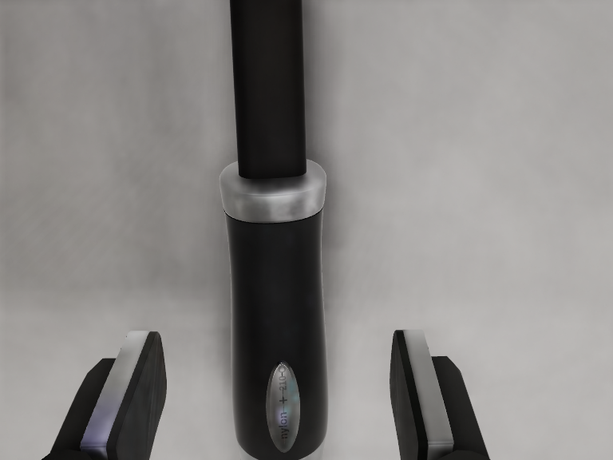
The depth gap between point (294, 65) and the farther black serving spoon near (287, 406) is 45 mm.
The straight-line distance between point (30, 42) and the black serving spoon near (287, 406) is 116 mm.
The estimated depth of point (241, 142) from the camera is 140 mm.
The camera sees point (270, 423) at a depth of 179 mm.
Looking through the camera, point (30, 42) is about 154 mm away.
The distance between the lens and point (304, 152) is 144 mm.
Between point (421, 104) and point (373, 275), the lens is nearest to point (421, 104).
